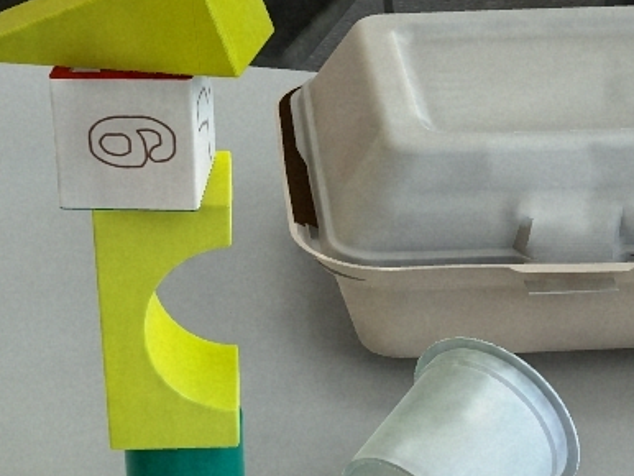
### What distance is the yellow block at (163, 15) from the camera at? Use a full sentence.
The estimated depth of the yellow block at (163, 15) from the camera is 34.2 centimeters.

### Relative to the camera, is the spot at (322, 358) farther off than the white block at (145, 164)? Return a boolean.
True

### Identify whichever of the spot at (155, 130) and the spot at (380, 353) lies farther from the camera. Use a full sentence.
Looking at the spot at (155, 130) and the spot at (380, 353), the one further back is the spot at (380, 353).

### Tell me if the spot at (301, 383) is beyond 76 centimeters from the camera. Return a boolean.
False

